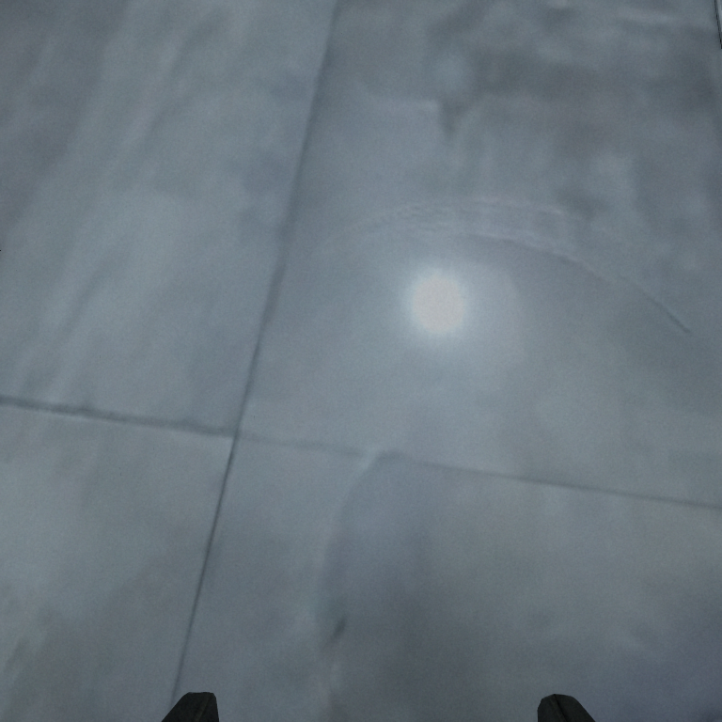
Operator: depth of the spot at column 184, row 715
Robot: 8.0 centimetres
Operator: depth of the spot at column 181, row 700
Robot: 8.4 centimetres
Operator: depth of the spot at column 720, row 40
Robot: 68.2 centimetres
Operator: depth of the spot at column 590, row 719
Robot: 8.0 centimetres
